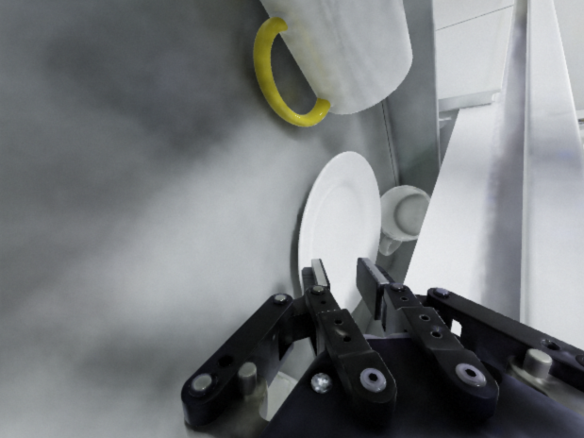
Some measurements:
The white mug near (346, 42) is how far from point (317, 426)? Answer in a sentence.
That's roughly 192 mm.
Distance of the white mug near (346, 42) from the lens? Tell me briefly.
Maybe 159 mm.
Do you think point (230, 400) or point (178, 131) is closer to the camera? Answer in a sentence.
Point (230, 400) is nearer.
the depth at point (217, 328)? Answer in a sentence.
I'd say 173 mm.
Next: point (317, 426) or point (238, 356), which is closer to the camera? Tell me briefly.
Should be point (317, 426).
How far is point (555, 88) from me, looking through this camera? Answer in a sentence.
Its depth is about 278 mm.
